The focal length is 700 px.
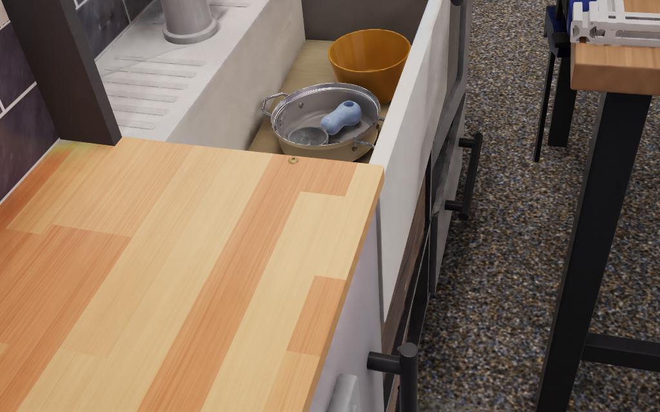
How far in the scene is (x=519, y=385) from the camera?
3.071 ft

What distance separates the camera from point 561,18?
2.140ft

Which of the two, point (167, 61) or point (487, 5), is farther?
point (487, 5)

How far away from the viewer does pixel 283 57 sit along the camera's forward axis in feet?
2.384

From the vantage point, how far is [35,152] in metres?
0.488

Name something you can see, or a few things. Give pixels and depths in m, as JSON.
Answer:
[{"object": "utensil", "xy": [343, 113], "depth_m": 0.638}]

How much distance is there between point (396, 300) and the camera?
753 millimetres

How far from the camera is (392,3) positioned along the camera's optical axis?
73.1 centimetres

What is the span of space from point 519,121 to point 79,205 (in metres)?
1.090

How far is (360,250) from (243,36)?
0.927 ft

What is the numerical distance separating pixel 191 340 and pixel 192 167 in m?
0.149

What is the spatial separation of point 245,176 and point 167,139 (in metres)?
0.079

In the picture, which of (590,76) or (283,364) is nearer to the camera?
(283,364)

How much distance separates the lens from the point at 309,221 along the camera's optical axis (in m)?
0.426

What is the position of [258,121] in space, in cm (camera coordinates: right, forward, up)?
(-7.0, 67.8, 8.3)

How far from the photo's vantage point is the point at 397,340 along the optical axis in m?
0.780

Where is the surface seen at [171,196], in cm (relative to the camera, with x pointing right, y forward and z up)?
(-10.3, 45.5, 0.7)

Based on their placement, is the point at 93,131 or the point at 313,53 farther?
the point at 313,53
